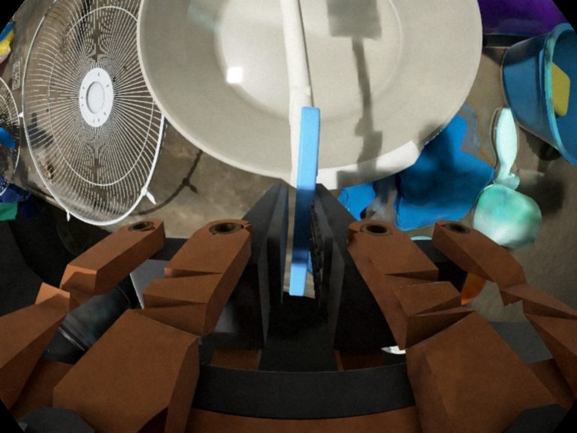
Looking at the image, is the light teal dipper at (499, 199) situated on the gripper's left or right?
right
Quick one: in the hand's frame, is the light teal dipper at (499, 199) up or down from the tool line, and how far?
Down 0.019 m.
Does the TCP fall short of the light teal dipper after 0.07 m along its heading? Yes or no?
Yes.
